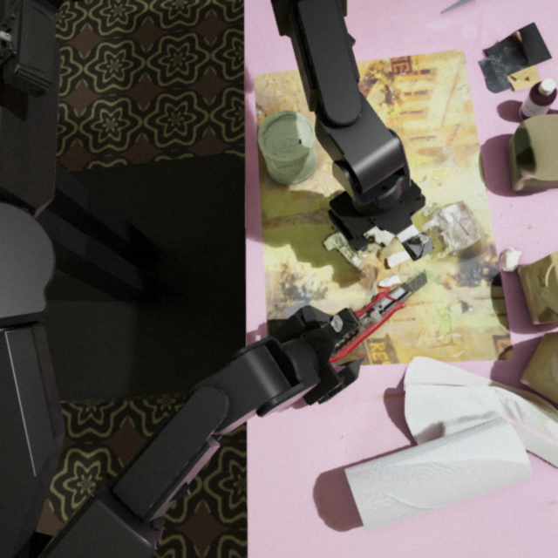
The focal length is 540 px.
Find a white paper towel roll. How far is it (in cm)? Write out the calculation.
Location: (468, 455)
Edge pixels: (354, 501), (523, 444)
Apparent span = √((523 - 354)² + (501 - 444)²) = 178 px
Physical span ≈ 20.6 cm
Distance from the camera = focal length × physical span / apparent span = 540 × 20.6 / 178 = 62.5 cm
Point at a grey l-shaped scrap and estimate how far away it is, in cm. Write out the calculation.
Location: (340, 241)
Edge pixels: (330, 236), (352, 264)
Apparent span = √((352 - 330)² + (264 - 236)²) = 36 px
Physical span ≈ 5.3 cm
Distance from the camera = focal length × physical span / apparent span = 540 × 5.3 / 36 = 79.5 cm
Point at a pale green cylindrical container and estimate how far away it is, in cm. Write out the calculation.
Location: (298, 161)
Edge pixels: (277, 111), (301, 182)
Apparent span = √((301 - 277)² + (182 - 111)²) = 75 px
Physical span ≈ 10.9 cm
Distance from the camera = focal length × physical span / apparent span = 540 × 10.9 / 75 = 78.5 cm
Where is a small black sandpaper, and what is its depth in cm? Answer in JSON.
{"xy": [494, 83], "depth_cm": 82.6}
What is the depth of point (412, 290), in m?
0.756
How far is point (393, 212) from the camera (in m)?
0.673
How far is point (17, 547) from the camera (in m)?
0.544
